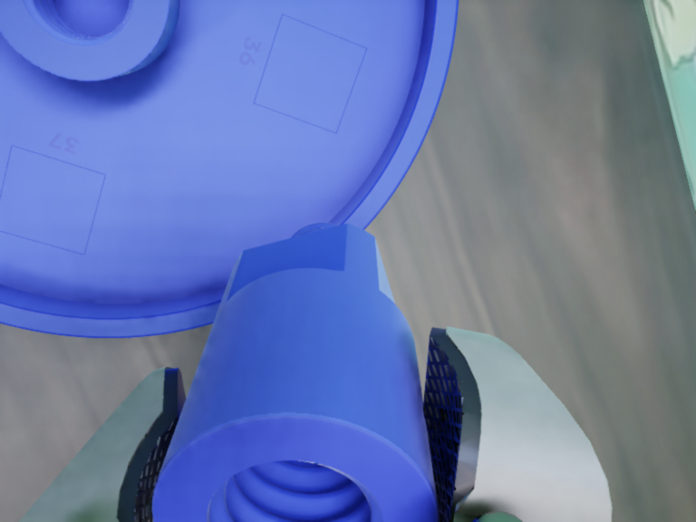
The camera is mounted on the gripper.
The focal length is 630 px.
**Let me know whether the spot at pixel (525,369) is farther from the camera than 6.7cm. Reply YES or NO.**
YES.

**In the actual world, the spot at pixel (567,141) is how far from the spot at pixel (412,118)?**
17.7cm.

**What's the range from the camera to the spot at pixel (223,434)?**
8.6cm.

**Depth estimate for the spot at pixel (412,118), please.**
18.9cm.

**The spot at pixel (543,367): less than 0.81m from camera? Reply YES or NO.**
YES.

